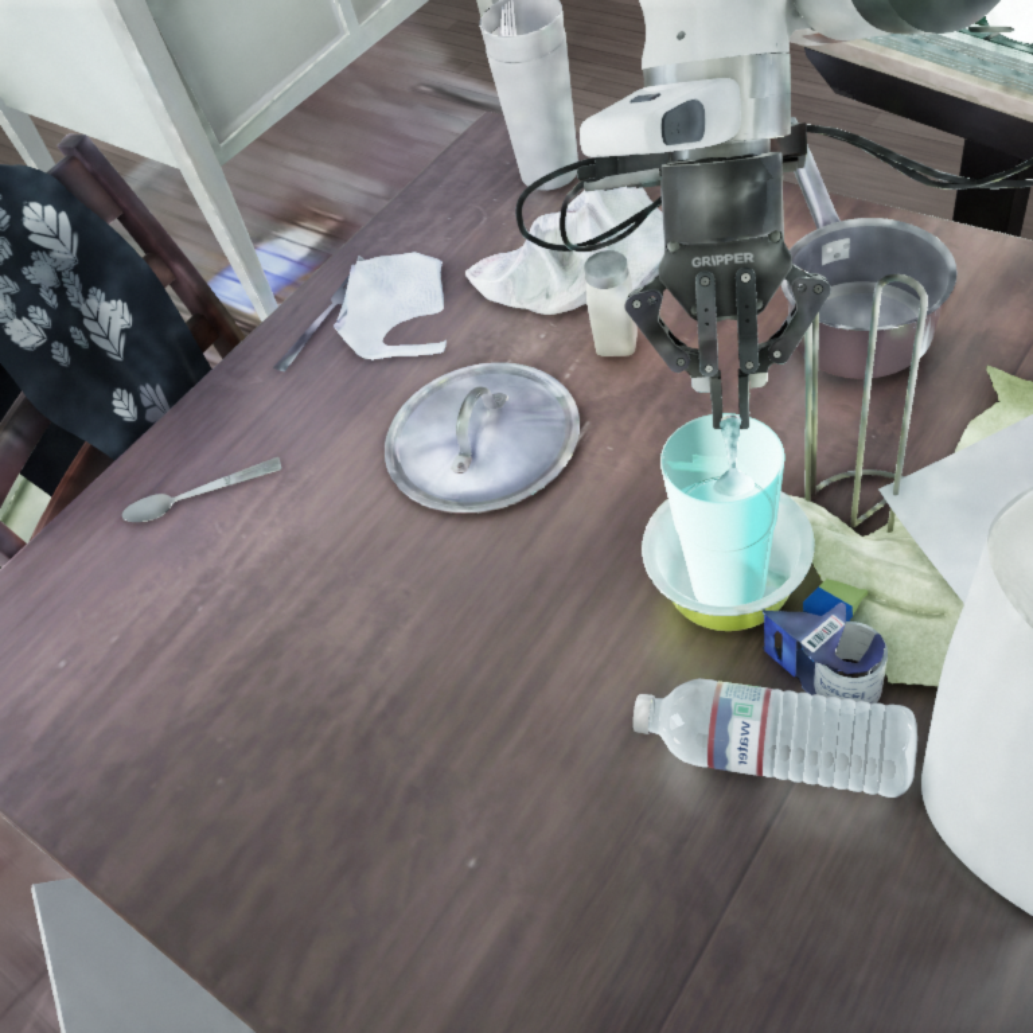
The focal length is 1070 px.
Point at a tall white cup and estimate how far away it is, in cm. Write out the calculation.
Location: (541, 75)
Edges: (499, 97), (570, 80)
Size in the image = sqrt((570 - 499)**2 + (97 - 80)**2) = 73 px
Real size ~ 8.1 cm
Distance from the camera = focal length * real size / size in the image = 1070 * 8.1 / 73 = 118.7 cm
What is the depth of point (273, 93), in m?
2.15
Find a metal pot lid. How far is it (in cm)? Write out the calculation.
Location: (486, 459)
Edges: (387, 469), (577, 406)
Size in the image = sqrt((577 - 387)**2 + (469 - 406)**2) = 200 px
Real size ~ 19.4 cm
Distance from the camera = focal length * real size / size in the image = 1070 * 19.4 / 200 = 103.8 cm
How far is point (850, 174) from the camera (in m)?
2.38
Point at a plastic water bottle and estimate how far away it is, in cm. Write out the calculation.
Location: (813, 722)
Edges: (777, 778), (789, 690)
Size in the image = sqrt((789 - 777)**2 + (778 - 690)**2) = 89 px
Real size ~ 6.3 cm
Distance from the camera = focal length * real size / size in the image = 1070 * 6.3 / 89 = 75.7 cm
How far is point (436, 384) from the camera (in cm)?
110.1
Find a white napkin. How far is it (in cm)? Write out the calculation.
Location: (389, 301)
Edges: (341, 308), (443, 302)
Size in the image = sqrt((443 - 341)**2 + (308 - 302)**2) = 102 px
Real size ~ 11.3 cm
Distance from the camera = focal length * real size / size in the image = 1070 * 11.3 / 102 = 118.5 cm
